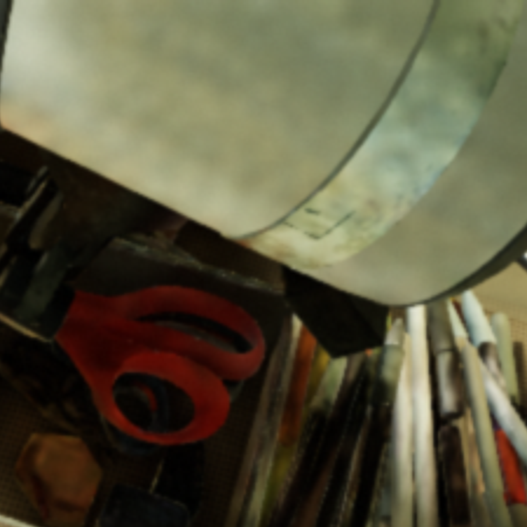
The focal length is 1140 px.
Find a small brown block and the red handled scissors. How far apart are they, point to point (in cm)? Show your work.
Small brown block: pixel (43, 457), depth ≈ 52.2 cm
Red handled scissors: pixel (97, 326), depth ≈ 51.6 cm
Difference across the image ≈ 6.5 cm
Depth difference = 52.2 − 51.6 = 0.6 cm
Distance = √(difference across the image² + depth difference²) = √(6.5² + 0.6²) = 6.5 cm
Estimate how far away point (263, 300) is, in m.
0.548
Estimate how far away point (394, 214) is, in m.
0.242
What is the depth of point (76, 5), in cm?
20.9
